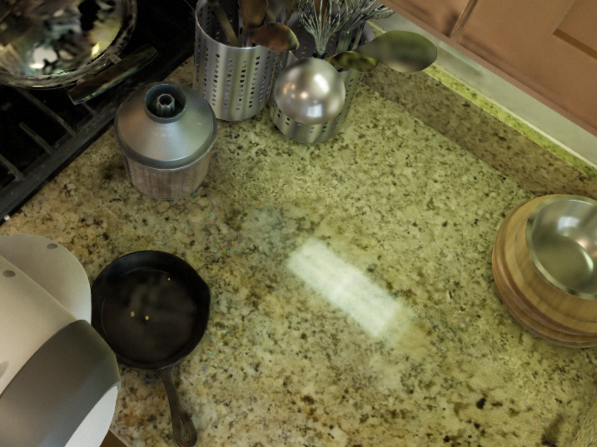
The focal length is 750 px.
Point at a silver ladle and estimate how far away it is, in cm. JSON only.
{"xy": [304, 84], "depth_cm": 88.0}
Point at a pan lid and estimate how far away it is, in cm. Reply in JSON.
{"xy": [26, 39], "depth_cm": 104.4}
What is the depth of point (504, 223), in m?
1.002
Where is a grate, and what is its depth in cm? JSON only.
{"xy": [79, 138], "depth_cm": 108.8}
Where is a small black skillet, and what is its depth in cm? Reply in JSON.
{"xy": [131, 295], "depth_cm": 98.7}
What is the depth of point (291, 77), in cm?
88.9
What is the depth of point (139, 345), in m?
0.955
